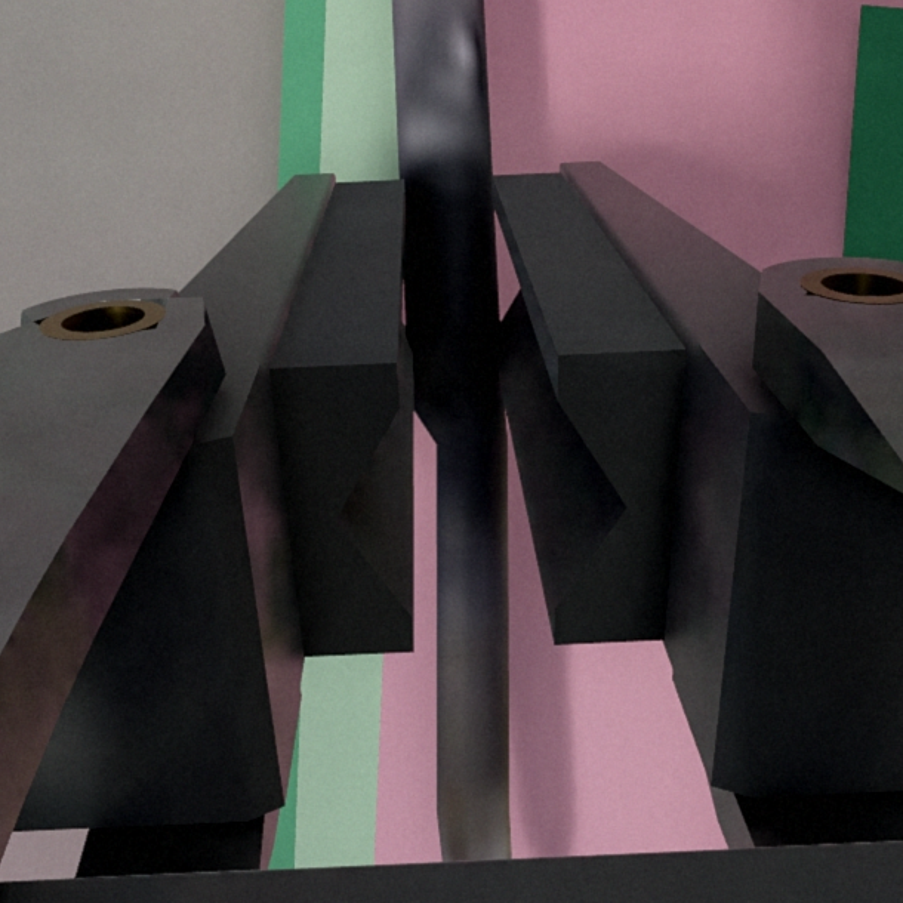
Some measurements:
Question: What move in the plane at right angles to the fingers makes the tool tip face the dark green paper strip at 893,40 head-on? No need to be exact.
Answer: 6 centimeters right and 2 centimeters up to line up with the dark green paper strip at 893,40.

